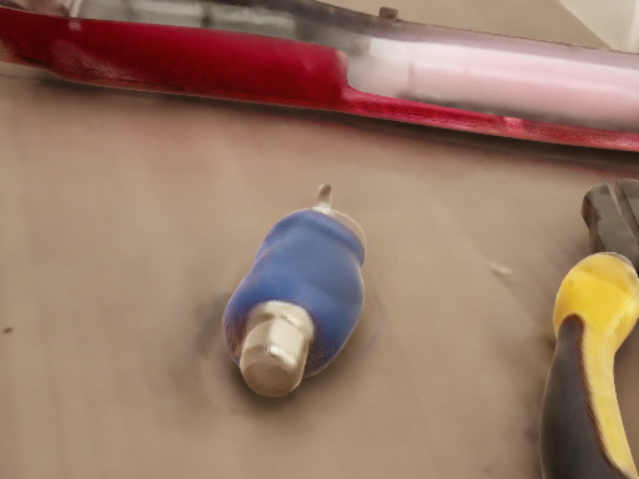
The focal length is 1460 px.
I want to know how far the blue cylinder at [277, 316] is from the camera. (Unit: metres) 0.318
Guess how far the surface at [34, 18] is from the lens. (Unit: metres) 0.444
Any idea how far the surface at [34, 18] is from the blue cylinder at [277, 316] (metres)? 0.170
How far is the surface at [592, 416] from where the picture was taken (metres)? 0.297
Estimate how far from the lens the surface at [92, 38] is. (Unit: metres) 0.448
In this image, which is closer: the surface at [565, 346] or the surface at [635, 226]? surface at [565, 346]
